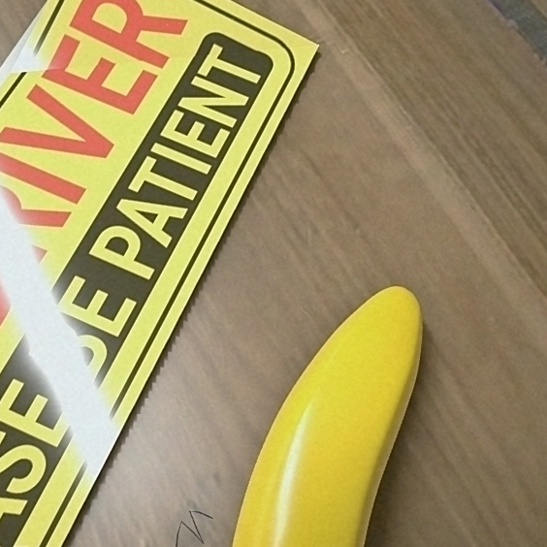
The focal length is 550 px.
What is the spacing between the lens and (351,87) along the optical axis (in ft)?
0.712

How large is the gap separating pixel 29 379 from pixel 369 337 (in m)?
0.106

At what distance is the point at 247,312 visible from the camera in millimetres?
186

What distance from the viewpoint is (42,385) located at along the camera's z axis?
0.173 meters

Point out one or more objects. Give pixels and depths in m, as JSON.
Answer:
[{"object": "yellow banana", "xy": [300, 539], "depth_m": 0.132}]

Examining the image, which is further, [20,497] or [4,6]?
[4,6]

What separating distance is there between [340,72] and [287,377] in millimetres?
124

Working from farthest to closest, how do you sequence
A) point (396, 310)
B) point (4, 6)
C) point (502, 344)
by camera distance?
1. point (4, 6)
2. point (502, 344)
3. point (396, 310)

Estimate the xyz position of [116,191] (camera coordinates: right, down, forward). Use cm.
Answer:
(-5.5, -2.9, 19.5)

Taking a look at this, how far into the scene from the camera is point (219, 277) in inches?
7.47

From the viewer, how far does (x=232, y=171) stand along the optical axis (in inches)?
7.83

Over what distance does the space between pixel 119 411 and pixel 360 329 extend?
3.09 inches

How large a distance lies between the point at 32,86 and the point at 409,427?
182mm

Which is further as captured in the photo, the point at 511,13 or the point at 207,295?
the point at 511,13

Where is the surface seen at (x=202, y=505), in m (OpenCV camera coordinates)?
(-0.021, 0.070, 0.166)

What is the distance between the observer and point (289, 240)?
0.195 meters

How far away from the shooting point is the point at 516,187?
205mm

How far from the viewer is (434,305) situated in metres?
0.189
